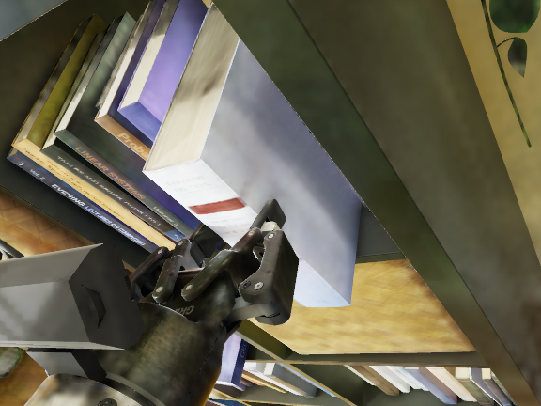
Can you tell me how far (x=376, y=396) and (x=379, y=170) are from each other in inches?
35.16

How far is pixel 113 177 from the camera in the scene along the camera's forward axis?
49.6 cm

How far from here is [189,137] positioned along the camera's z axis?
32.6 centimetres

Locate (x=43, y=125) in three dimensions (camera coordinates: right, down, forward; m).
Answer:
(-0.224, -0.077, 0.481)

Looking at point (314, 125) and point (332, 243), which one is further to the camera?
point (332, 243)

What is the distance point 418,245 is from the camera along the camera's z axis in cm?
44.8

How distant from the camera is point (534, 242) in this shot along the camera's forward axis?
1.175 metres

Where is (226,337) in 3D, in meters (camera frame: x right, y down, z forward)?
(-0.025, 0.078, 0.284)

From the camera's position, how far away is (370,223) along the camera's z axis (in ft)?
1.646

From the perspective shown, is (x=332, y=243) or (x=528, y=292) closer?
(x=332, y=243)

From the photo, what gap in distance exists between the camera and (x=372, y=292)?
0.599 meters

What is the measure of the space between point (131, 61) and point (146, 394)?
311 mm

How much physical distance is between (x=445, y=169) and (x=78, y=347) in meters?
0.401

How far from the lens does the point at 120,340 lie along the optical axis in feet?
0.646

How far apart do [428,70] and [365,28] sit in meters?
0.179

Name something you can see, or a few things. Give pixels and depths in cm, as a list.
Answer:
- slim dark book (113,223): 57.6 cm
- tan book (85,33): 54.4 cm
- dark grey book (125,198): 52.5 cm

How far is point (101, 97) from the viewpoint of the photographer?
477mm
